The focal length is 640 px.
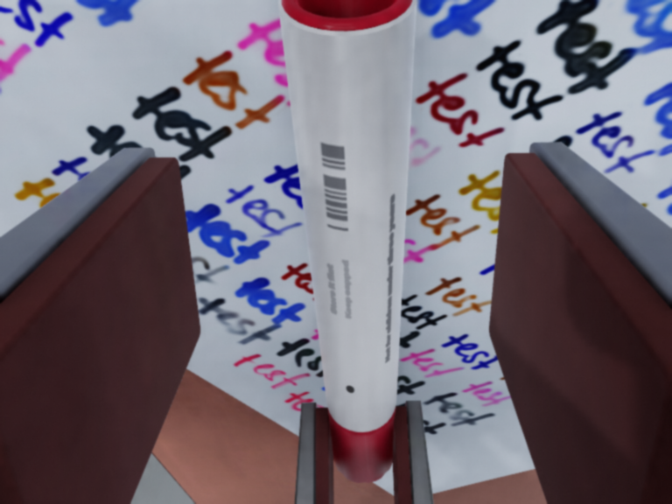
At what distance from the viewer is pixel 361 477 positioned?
167 mm

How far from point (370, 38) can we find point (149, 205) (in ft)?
0.102

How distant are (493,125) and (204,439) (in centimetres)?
17.5

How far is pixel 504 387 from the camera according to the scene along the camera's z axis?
213 millimetres

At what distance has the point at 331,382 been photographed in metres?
0.135

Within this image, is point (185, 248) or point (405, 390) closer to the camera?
point (185, 248)

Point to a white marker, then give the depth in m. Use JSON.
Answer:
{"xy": [360, 277], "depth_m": 0.104}

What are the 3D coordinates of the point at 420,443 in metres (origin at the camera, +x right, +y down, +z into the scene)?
(0.020, 0.045, 0.149)

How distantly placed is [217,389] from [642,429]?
194 mm

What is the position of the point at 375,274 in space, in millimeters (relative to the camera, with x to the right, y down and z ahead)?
(6, 4, 104)

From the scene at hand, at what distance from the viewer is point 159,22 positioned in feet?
0.370

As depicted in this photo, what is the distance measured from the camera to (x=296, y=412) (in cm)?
22.7

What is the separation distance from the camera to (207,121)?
12.9 cm

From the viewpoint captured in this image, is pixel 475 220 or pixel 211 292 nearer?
pixel 475 220

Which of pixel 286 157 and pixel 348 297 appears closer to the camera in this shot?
pixel 348 297

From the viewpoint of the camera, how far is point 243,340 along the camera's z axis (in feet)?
0.627

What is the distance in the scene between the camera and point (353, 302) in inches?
4.29
